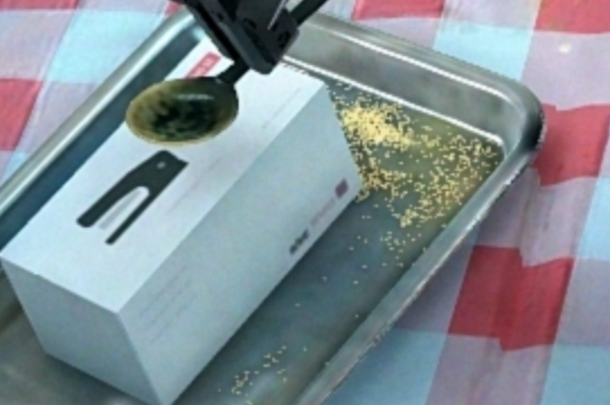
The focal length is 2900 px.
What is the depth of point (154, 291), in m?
1.022
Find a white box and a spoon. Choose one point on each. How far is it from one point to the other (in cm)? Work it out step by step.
White box: at (217, 237), depth ~ 104.2 cm
Spoon: at (169, 124), depth ~ 99.0 cm
Offset in the image plane ~ 4.4 cm
Depth offset = 104.2 - 99.0 = 5.2 cm
Straight-line distance = sqrt(offset in the image plane**2 + depth offset**2) = sqrt(4.4**2 + 5.2**2) = 6.8 cm
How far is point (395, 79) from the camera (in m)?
1.134
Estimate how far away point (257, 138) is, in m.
1.055
